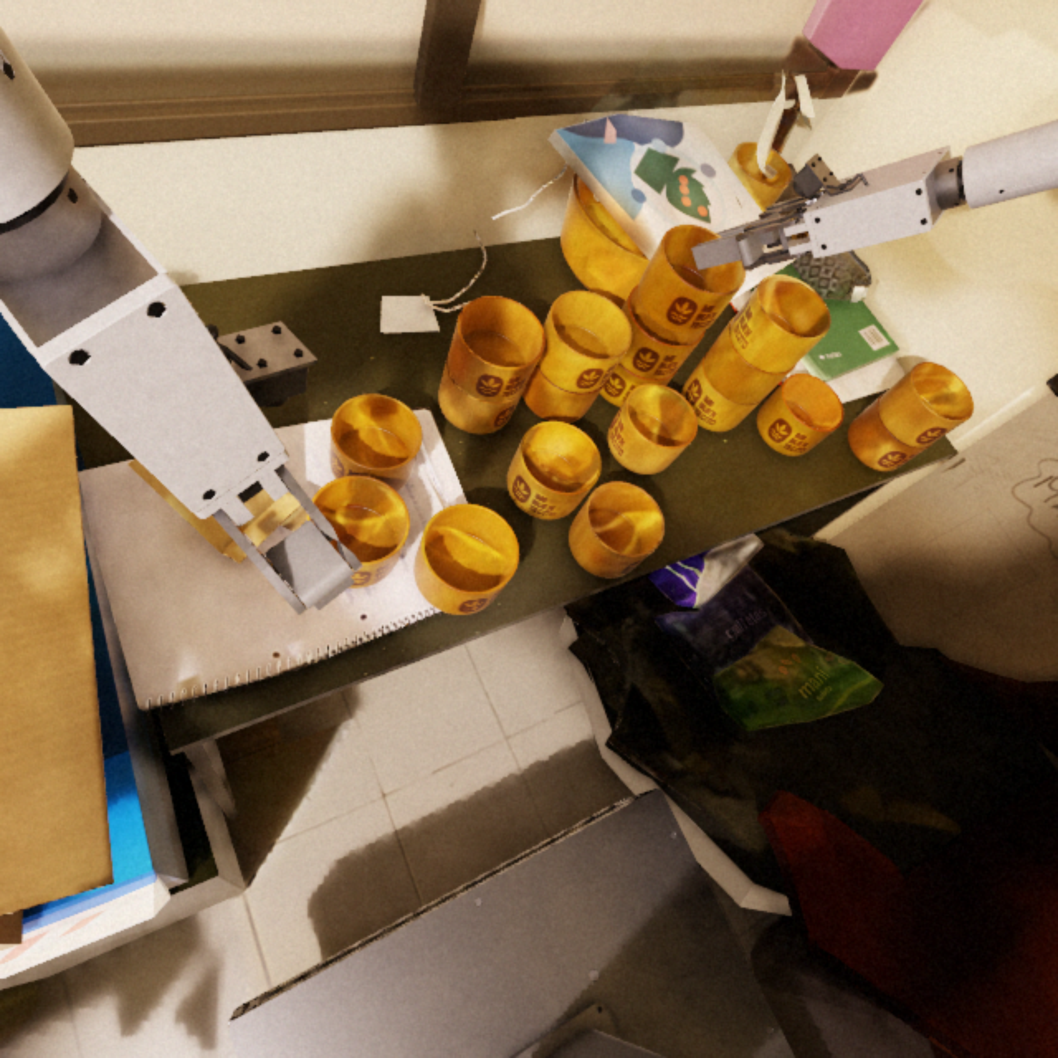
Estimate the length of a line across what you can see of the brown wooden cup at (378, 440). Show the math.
True size: about 8.2 cm
Opposite edges: (330, 431), (419, 448)
Apparent size = sqrt((419 - 330)^2 + (448 - 431)^2) = 91 px
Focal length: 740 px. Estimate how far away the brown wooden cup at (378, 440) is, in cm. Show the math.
Depth = focal length * true size / apparent size = 740 * 8.2 / 91 = 66.7 cm
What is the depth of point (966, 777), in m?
1.028
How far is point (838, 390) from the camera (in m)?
0.972
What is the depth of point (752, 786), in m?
0.905
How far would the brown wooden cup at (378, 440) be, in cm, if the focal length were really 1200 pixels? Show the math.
Depth = focal length * true size / apparent size = 1200 * 8.2 / 91 = 108.1 cm
